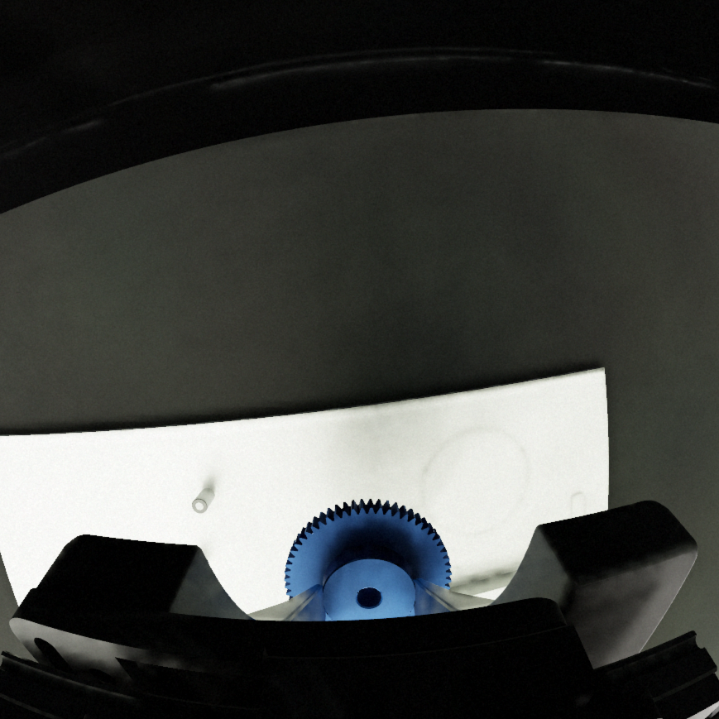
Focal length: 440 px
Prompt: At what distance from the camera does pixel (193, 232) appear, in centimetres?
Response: 21.3 centimetres

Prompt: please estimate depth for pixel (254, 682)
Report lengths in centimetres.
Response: 3.6 centimetres

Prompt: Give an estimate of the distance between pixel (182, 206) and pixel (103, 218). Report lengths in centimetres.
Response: 4.9 centimetres

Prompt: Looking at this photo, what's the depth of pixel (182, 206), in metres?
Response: 0.212 metres

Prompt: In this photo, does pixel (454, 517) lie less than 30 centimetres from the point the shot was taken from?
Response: yes

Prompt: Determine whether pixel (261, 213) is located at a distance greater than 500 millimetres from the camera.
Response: no

